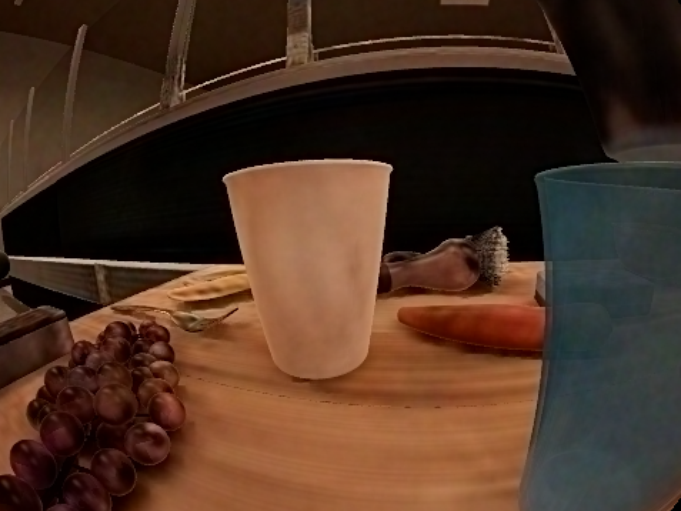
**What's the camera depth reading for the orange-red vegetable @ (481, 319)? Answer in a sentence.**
The depth is 16.1 cm.

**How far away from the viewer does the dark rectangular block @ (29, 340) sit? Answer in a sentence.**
That's 11.6 cm.

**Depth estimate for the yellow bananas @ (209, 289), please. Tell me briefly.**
26.5 cm from the camera.

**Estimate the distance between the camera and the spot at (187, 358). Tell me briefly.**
16.7 cm from the camera.

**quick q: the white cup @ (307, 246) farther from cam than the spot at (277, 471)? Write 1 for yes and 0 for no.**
1

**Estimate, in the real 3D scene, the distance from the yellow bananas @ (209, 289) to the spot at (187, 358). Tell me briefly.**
Best guess: 10.8 cm.

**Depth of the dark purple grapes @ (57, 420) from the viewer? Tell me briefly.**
Somewhere near 5.6 cm.

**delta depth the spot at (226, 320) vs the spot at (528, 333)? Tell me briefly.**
9.0 cm behind.

